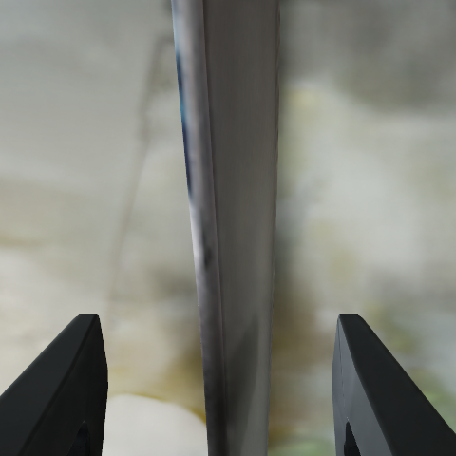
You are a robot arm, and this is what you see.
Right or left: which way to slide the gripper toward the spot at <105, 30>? Left.
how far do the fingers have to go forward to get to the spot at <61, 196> 2.1 centimetres.
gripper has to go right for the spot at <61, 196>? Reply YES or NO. NO.
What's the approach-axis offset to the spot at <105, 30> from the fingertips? 2.1 centimetres.
